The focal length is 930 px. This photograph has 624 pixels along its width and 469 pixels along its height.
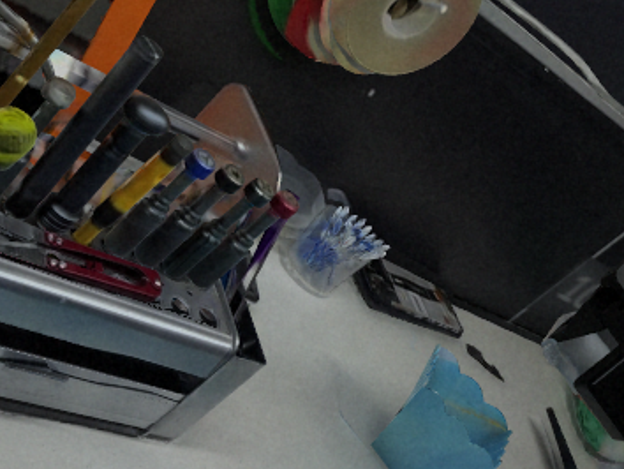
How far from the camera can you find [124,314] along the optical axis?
0.469 meters

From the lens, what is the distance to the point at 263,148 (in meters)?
0.554

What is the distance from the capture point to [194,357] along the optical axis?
0.512 meters

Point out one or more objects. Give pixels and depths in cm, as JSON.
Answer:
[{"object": "light blue scalloped tub", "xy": [452, 404], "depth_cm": 77.1}]

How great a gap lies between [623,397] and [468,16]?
0.275m

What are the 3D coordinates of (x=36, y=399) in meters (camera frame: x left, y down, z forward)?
(0.146, 0.087, 0.490)

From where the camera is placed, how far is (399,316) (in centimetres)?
93.2

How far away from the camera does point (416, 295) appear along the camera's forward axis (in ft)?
3.207

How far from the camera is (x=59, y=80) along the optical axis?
0.403 meters

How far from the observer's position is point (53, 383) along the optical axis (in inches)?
18.97

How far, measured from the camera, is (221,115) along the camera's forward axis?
0.595 meters

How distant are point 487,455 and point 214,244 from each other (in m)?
0.304

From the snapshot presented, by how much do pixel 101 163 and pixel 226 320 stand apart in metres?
0.132

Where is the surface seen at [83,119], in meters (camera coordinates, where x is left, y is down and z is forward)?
(0.103, -0.052, 0.412)

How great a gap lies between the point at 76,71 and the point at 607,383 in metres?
0.340
